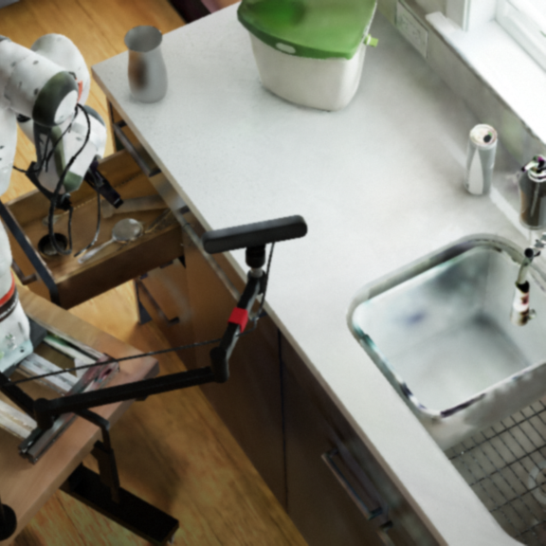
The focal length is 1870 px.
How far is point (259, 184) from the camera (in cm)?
386.5
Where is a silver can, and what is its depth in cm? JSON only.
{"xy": [479, 171], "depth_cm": 374.1}
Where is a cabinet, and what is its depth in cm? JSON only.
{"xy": [338, 504], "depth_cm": 389.3}
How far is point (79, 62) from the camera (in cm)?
347.7
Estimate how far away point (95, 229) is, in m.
4.218
